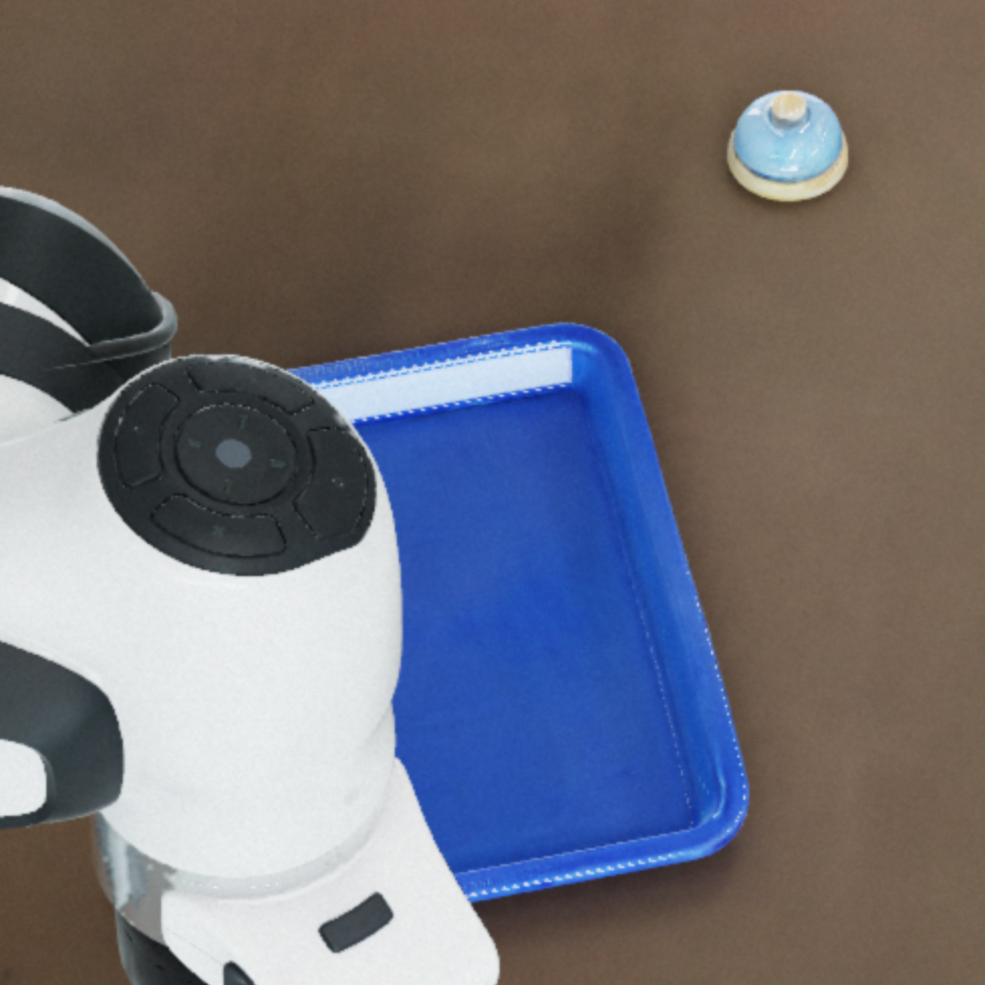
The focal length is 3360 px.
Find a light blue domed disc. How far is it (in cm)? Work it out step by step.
Position in the image: (776, 146)
Opposite edges: (729, 146), (847, 146)
Apparent size = 847 - 729 = 118 px
Real size ≈ 6.5 cm
Depth = focal length × real size / apparent size = 3360 × 6.5 / 118 = 185.1 cm
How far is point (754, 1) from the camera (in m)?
1.951
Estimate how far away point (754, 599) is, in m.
1.676
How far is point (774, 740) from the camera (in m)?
1.621
